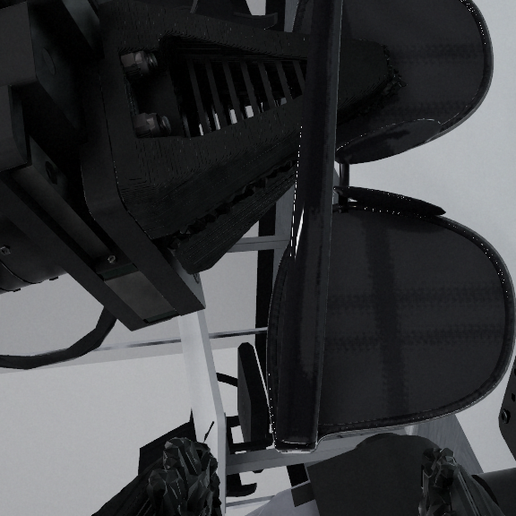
Query: in my own camera frame should I move up or down so I'm pointing straight at the spot at 24,63
Result: Up
Query: Check: the black sunglasses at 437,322 lies to the left of the end effector? (yes/no)
Result: No
Query: how far is the spot at 24,63 off the gripper centerline, left or right? (in meters)
Result: Left 0.072 meters
Query: How far forward of the tool tip is the black sunglasses, along the tool axis? (in meters)
Result: Approximately 0.090 meters
